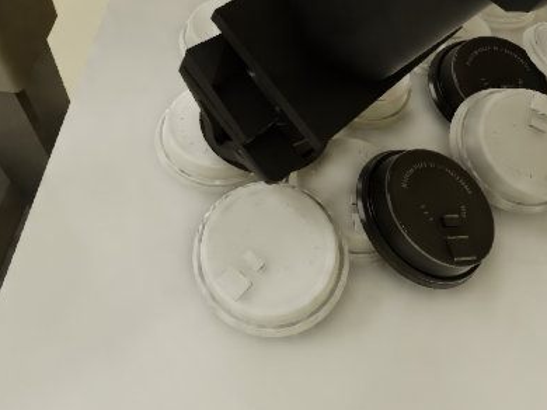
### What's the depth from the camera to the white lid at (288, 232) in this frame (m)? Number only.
0.223

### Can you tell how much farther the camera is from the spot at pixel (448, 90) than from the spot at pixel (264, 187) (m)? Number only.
0.073

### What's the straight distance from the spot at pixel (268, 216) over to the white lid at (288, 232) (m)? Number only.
0.013

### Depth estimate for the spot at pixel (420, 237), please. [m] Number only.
0.232

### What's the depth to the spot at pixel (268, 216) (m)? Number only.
0.226

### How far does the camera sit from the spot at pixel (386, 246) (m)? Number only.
0.236

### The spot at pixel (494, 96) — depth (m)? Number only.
0.278

